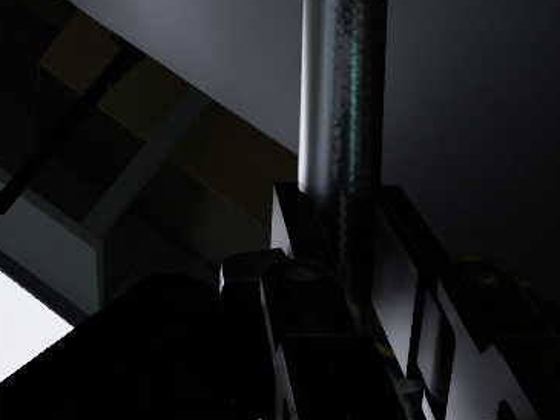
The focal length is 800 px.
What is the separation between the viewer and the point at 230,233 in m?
1.83

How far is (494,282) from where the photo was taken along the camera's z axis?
0.417ft

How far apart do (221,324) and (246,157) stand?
1483 mm

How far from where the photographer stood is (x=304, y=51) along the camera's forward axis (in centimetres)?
15.5

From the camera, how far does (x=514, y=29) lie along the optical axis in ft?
1.22

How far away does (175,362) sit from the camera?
0.380 ft

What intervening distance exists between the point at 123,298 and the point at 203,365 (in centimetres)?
1.5

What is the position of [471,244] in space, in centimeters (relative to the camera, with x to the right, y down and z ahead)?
(12.8, 2.2, 56.6)

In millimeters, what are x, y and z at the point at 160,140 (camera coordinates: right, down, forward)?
(-222, -129, 1461)

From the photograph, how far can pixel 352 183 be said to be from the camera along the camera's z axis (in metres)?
0.16

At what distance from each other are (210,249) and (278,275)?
1.90m

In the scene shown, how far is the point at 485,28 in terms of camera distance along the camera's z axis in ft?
1.25

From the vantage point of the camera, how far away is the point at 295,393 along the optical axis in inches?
3.67

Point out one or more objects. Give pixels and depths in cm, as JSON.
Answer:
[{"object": "marker pen", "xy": [345, 72], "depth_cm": 15.2}]
